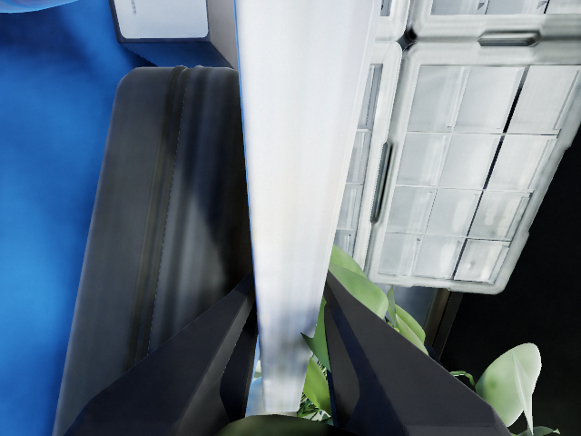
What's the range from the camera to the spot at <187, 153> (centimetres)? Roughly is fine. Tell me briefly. Measured from the camera, the spot at <187, 153> is 8 centimetres away.
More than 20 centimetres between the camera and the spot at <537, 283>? yes
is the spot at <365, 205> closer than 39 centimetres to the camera yes
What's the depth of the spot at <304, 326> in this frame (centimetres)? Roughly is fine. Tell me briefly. From where the picture was taken, the spot at <304, 326> is about 7 centimetres away.
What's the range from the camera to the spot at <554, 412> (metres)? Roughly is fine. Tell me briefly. From the lens, the spot at <554, 412> is about 0.25 metres away.
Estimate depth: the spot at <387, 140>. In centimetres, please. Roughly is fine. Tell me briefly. The z-distance from the camera to the spot at <387, 140> is 21 centimetres.
